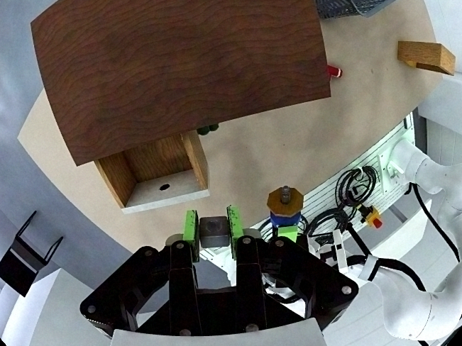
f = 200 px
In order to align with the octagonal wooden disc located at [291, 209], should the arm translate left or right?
Right.
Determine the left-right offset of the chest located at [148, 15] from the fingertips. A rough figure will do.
4 cm left.
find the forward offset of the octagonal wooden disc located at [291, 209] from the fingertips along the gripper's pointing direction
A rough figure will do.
4 cm.
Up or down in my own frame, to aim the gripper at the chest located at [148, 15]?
Up.
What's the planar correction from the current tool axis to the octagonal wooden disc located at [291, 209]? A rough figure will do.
9 cm right, 3 cm down.
